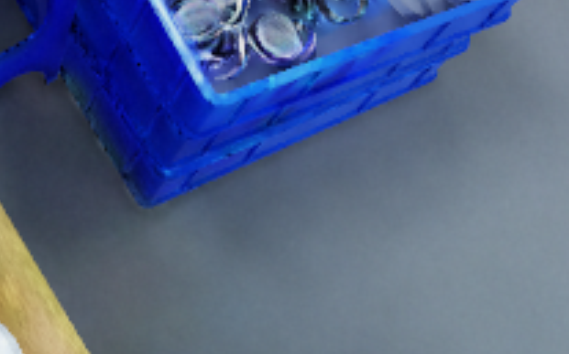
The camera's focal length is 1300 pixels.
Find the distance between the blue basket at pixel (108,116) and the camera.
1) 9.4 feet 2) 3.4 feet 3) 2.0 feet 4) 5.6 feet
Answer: 4
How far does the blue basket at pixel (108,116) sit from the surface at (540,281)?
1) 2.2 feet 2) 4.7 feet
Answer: 1
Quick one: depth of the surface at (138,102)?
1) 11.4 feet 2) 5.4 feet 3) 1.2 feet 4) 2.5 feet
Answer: 2
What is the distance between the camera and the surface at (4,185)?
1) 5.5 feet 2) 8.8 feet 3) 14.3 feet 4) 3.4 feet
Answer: 1
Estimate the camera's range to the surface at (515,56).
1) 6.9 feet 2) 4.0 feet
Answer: 1
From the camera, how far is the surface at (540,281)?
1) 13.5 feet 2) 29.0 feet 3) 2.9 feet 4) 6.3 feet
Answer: 4
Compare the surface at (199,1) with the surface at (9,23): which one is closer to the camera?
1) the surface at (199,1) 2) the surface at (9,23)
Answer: 1
